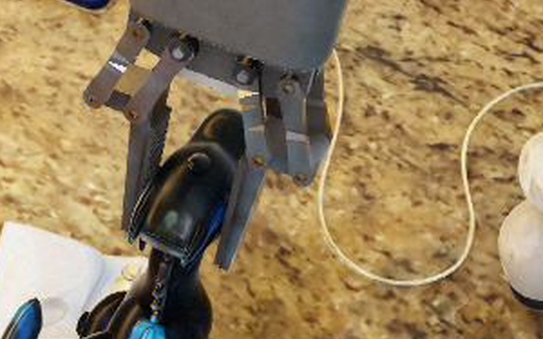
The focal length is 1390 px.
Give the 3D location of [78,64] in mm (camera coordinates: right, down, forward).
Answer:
(-133, -73, 962)

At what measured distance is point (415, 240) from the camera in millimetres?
899

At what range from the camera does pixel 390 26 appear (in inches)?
39.10

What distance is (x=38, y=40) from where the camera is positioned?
3.188 feet

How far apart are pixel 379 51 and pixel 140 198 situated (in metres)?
0.390

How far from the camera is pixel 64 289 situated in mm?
831

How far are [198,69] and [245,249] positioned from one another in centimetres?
32.0

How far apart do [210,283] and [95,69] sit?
0.606 ft

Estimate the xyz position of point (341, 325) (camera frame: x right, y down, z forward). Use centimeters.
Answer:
(4.4, 9.7, 86.3)

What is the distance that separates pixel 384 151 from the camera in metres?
0.935

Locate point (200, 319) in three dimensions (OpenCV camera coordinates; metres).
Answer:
(-0.035, 0.074, 0.681)

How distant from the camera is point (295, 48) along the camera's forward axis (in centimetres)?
55.2

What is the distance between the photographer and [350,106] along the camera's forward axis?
3.130 ft

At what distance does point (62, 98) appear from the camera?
37.25 inches

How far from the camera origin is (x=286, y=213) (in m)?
0.906
